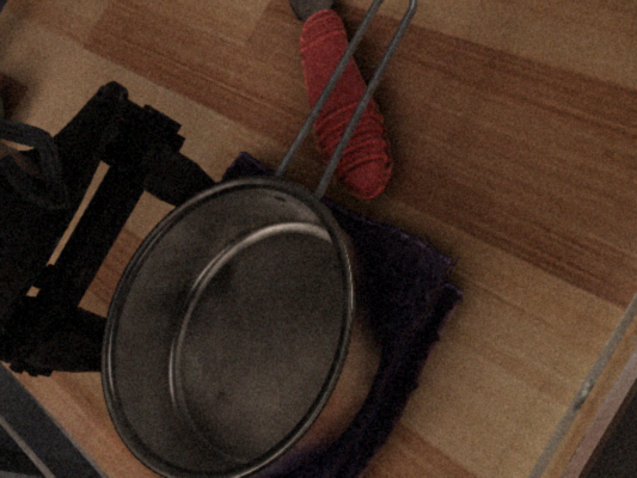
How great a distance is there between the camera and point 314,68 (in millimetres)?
315

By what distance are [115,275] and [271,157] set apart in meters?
0.085

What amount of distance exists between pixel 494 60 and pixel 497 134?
28 mm

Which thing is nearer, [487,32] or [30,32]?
[487,32]

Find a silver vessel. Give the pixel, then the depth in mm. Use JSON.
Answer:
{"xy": [257, 366], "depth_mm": 293}

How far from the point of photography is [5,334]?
0.943ft

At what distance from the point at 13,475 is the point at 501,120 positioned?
1147 millimetres

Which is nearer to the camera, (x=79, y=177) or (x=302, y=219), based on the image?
(x=79, y=177)

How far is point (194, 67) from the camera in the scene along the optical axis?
379mm

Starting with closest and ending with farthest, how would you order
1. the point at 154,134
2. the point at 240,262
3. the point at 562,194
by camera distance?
the point at 562,194 < the point at 154,134 < the point at 240,262

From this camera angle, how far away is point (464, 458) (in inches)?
9.87

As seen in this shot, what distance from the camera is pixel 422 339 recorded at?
267 millimetres

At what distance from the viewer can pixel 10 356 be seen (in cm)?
29.2

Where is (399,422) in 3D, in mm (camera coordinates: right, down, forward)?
(25, 56, 266)

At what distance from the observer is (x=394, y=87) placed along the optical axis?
0.313m

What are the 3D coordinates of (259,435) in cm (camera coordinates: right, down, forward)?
(-1.9, 6.3, 28.2)

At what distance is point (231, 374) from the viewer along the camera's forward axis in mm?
298

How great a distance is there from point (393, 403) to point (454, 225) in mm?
60
